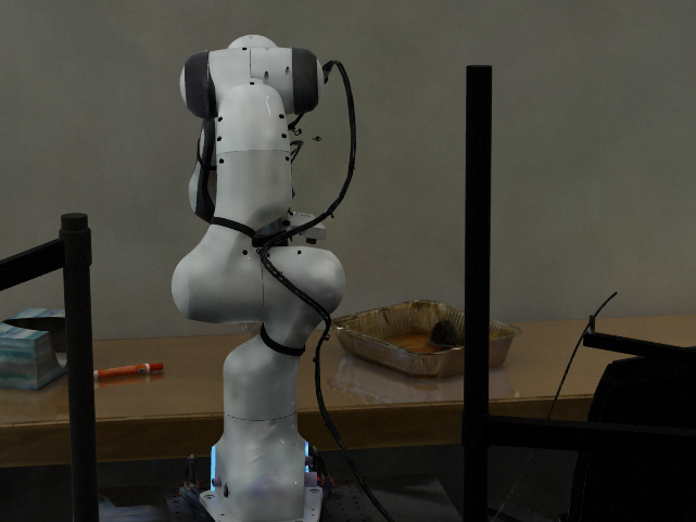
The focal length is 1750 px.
How far from the camera would you say the black utensil at x=446, y=333 is? (Unit: feet)
Answer:
11.2 feet
So how far away from us is pixel x=662, y=215 in this picture? (Unit: feet)
Answer:
11.9 feet
Estimate how far from the lens pixel x=625, y=376 is. (Unit: feet)
Answer:
9.1 feet
Which is farther out, pixel x=480, y=294 or pixel x=154, y=441?
Answer:
pixel x=154, y=441
which one closer to camera, pixel x=241, y=487 or pixel x=435, y=113?
Answer:
pixel x=241, y=487
